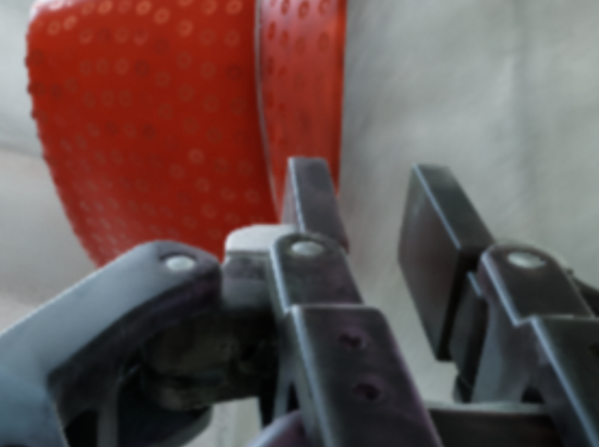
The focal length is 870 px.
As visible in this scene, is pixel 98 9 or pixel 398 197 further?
pixel 98 9

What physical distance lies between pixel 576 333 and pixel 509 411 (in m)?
0.012

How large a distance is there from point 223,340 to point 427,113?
0.129 m

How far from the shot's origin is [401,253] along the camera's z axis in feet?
0.567

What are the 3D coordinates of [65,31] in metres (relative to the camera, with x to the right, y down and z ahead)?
(-0.069, -0.057, 0.253)

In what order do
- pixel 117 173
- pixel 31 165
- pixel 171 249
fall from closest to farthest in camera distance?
pixel 171 249 → pixel 117 173 → pixel 31 165

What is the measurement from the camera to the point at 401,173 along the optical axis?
0.744ft

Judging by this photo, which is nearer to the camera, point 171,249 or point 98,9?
point 171,249

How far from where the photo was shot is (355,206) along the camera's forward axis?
0.231 metres

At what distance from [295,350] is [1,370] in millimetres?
32

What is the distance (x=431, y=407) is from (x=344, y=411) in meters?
0.018

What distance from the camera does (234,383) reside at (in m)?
0.123

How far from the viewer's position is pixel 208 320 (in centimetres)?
11.7

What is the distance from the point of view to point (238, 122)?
237mm

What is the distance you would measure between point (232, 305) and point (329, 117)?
0.085 m

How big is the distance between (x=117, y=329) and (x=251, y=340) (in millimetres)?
25

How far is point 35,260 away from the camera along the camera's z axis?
0.433 m

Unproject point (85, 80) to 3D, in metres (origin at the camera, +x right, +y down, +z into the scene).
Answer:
(-0.063, -0.042, 0.250)

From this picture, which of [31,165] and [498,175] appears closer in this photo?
[498,175]

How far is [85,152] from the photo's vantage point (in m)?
0.262

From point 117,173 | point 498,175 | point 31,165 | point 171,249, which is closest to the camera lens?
point 171,249

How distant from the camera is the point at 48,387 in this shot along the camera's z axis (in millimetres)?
90

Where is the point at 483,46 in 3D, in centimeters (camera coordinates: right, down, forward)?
(4.9, -4.7, 23.5)
